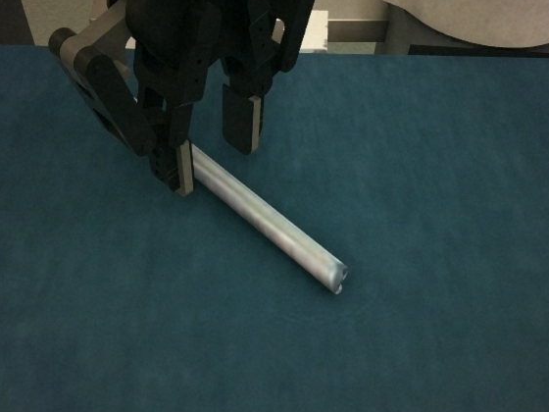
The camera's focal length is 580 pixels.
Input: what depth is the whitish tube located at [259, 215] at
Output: 307 millimetres
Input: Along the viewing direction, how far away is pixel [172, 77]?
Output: 255 millimetres
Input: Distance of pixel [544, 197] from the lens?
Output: 343 millimetres
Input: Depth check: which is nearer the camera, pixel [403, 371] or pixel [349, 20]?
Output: pixel [403, 371]
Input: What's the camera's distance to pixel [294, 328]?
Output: 279 millimetres
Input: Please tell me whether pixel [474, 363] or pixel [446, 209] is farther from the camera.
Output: pixel [446, 209]
